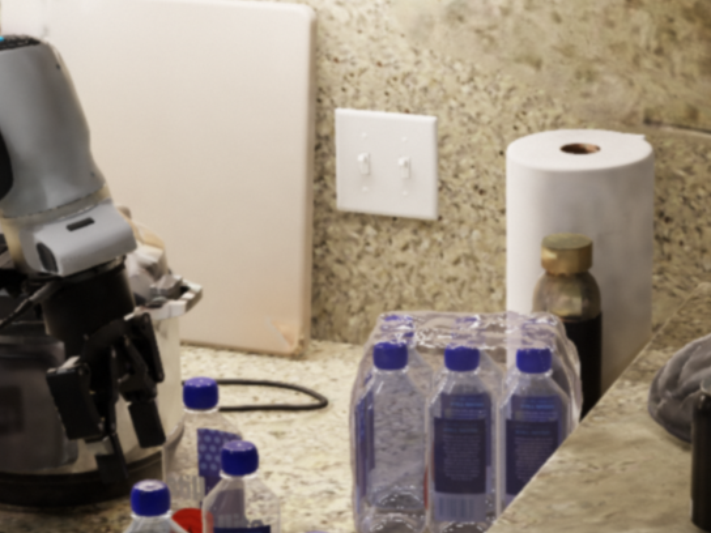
Estimate how far from the lens the surface at (231, 197) is. Measure in cm. Say it as you would aloud.
two hundred eighty-seven centimetres
From where this photo was taken, how far away is the surface at (90, 43), in cm? Say it as you would aloud.
two hundred ninety-one centimetres
distance camera the surface at (166, 243)
Measure in cm. Say it as you would aloud.
two hundred ninety-two centimetres
What's the camera depth reading for the surface at (3, 165), in cm? Say it as you would aloud.
two hundred centimetres
how much deeper in the frame is the surface at (575, 221) than the surface at (92, 204)
Measure in cm. Say it as you would aloud.
fifty-four centimetres
Please report the distance between the lens and the surface at (686, 434). Measure in cm. Say it as you would aloud.
two hundred thirty-two centimetres
Using depth, how far is the surface at (92, 204) from the surface at (575, 221), in cm? Say it as you would aloud.
sixty-eight centimetres
